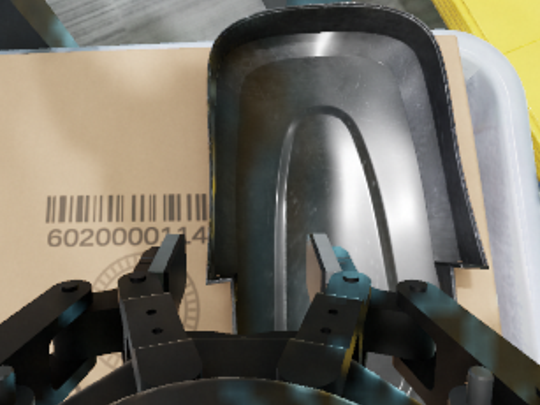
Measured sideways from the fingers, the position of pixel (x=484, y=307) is 0.141 meters right.
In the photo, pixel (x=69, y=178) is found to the left of the gripper.
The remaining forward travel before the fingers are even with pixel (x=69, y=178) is 0.136 meters.
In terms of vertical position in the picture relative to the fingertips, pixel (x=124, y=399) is further down.
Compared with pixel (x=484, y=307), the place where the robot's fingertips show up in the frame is higher.
